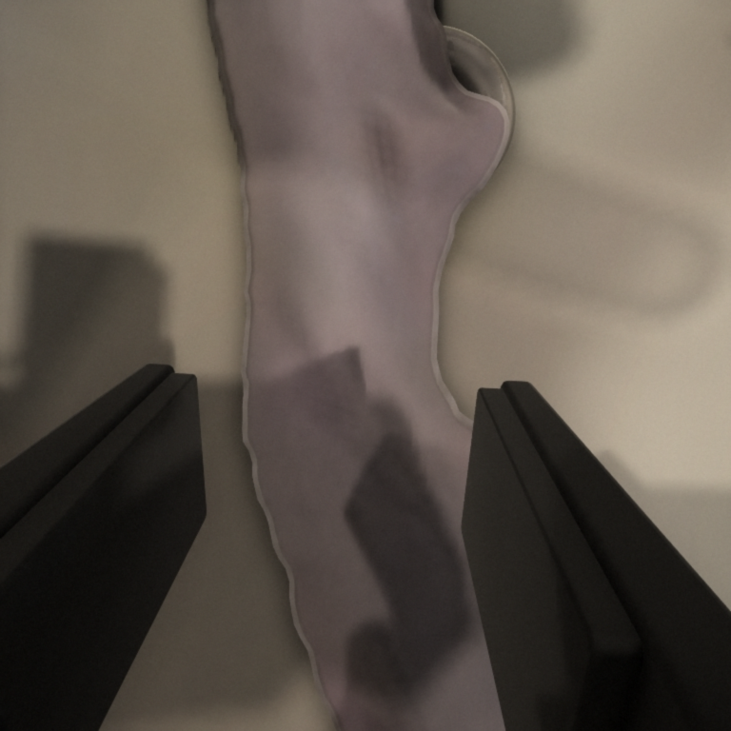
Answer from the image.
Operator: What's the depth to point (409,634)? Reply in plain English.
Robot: In camera coordinates, point (409,634) has a depth of 11.3 centimeters.
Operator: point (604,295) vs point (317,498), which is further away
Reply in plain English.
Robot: For point (604,295) versus point (317,498), the deeper object is point (604,295).
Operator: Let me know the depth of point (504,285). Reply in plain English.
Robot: The camera sees point (504,285) at a depth of 16.5 centimeters.
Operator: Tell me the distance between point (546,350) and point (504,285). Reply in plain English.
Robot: The straight-line distance between point (546,350) and point (504,285) is 2.4 centimeters.
